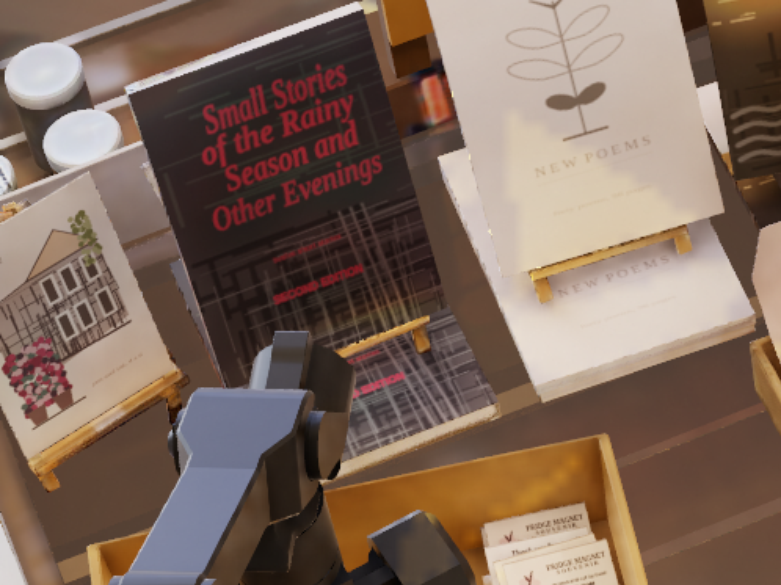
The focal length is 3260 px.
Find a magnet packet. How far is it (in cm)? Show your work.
Pixel: (518, 529)
Opposite edges: (484, 530), (587, 517)
Size in pixels = √((587 - 484)² + (530 - 517)²) = 104 px
Real size ≈ 6.2 cm
Depth = focal length · real size / size in pixels = 3260 · 6.2 / 104 = 194.3 cm
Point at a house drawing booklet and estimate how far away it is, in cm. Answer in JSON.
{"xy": [66, 364], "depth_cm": 197.6}
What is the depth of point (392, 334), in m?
2.00
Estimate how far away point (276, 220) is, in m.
1.93
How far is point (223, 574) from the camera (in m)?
1.54
